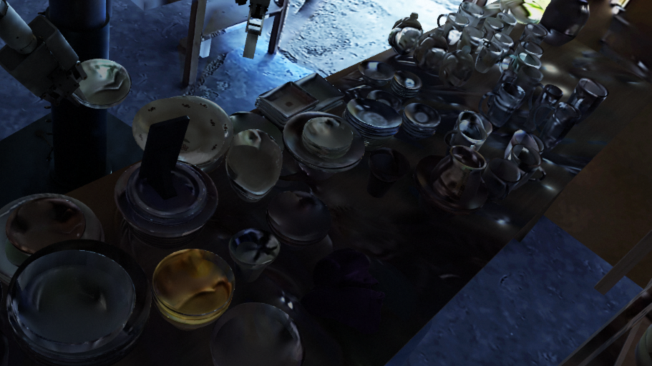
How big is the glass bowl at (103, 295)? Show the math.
Physical size ≈ 17.5 cm
Opposite edges: (11, 301), (135, 301)
Apparent size = 135 - 11 = 124 px
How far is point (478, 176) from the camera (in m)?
1.29
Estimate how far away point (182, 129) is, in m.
1.08
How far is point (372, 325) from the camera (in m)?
1.13
